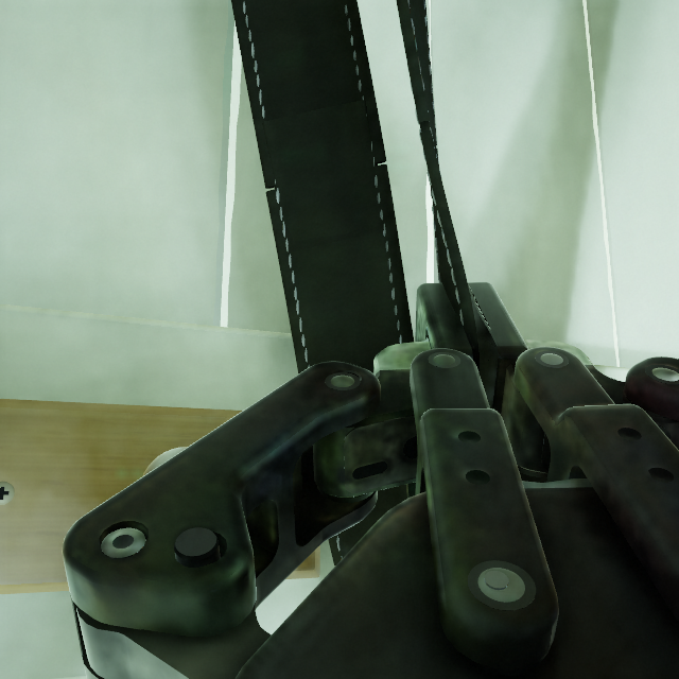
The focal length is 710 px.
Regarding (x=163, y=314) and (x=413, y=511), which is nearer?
(x=413, y=511)

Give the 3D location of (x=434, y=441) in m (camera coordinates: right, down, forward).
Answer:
(0.013, 0.014, 0.098)

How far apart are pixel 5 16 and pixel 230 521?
0.620 feet

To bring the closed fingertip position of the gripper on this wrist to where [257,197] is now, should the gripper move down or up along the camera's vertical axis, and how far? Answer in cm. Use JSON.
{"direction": "up", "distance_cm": 4.2}

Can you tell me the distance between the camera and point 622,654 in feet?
0.245

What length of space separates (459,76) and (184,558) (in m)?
0.245

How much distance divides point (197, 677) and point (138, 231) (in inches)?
6.26

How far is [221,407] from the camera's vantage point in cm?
19.6

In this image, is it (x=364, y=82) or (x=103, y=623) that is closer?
(x=103, y=623)

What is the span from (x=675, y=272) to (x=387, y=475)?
23.8 cm

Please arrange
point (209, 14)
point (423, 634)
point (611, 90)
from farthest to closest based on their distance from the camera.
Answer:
point (611, 90)
point (209, 14)
point (423, 634)

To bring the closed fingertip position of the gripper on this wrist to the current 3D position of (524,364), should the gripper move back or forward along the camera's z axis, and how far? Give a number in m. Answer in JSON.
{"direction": "back", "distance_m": 0.047}

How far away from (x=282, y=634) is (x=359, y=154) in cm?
12.3

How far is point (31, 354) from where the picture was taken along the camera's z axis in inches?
7.01

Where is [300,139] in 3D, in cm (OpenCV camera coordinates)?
(-0.9, -4.9, 17.3)

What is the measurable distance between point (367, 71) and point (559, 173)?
14.6 centimetres

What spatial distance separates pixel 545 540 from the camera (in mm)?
90

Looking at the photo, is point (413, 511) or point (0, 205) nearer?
point (413, 511)

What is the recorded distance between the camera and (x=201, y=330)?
0.197m

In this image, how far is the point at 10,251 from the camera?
0.650 ft

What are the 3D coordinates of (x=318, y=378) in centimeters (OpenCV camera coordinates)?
(-0.4, 0.7, 12.1)

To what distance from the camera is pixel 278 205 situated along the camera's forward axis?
6.88 inches

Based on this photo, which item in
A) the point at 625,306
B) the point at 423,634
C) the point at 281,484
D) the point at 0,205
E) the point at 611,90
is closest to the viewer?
the point at 423,634

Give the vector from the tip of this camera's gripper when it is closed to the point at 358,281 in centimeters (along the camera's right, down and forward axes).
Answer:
(-2.2, -1.0, 0.2)

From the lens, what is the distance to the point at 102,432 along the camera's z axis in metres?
0.170

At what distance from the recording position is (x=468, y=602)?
0.072m

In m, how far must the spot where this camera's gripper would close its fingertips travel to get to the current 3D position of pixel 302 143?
0.056
